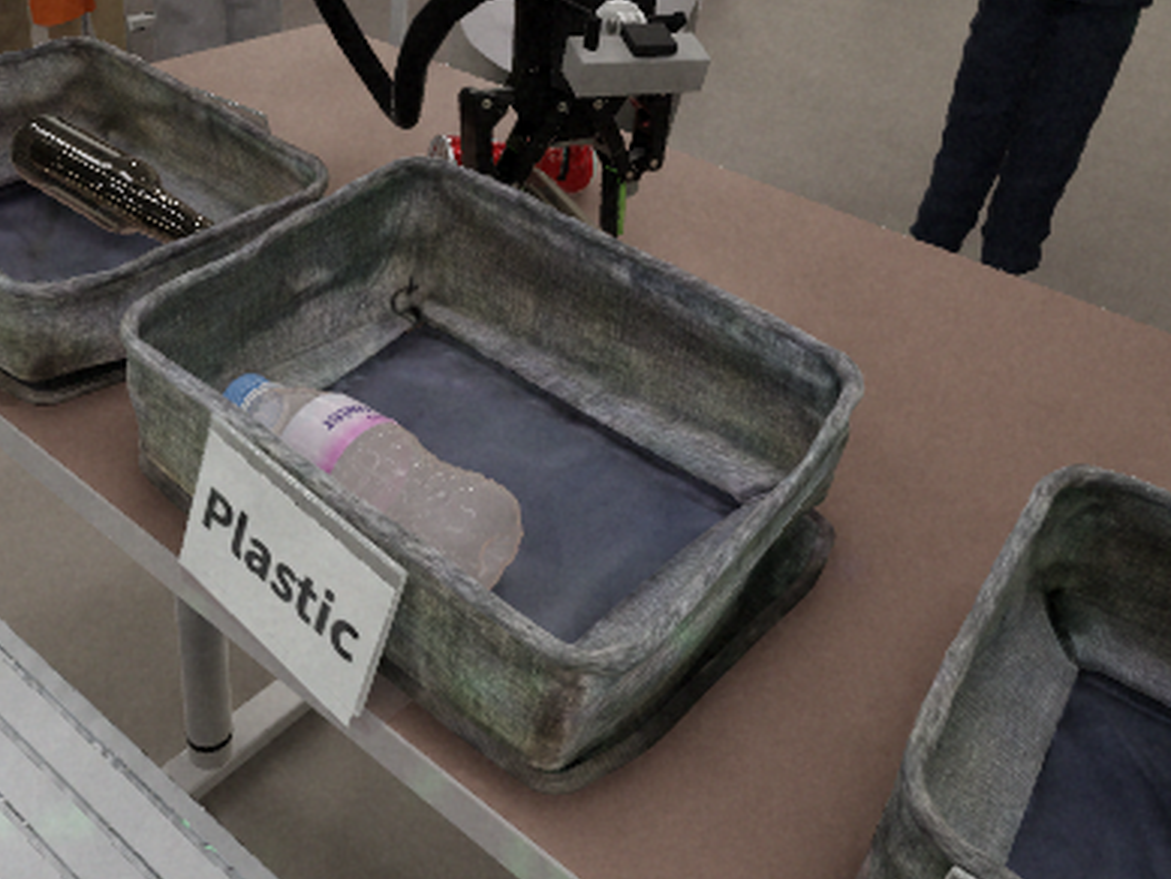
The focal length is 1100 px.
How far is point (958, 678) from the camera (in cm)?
37.5
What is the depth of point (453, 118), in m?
0.988
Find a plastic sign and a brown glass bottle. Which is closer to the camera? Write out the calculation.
Plastic sign: at (341, 579), depth ≈ 42.4 cm
Brown glass bottle: at (88, 161), depth ≈ 72.8 cm
Compare the depths: 42.4 < 72.8
Answer: plastic sign
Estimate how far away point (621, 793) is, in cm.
42.2
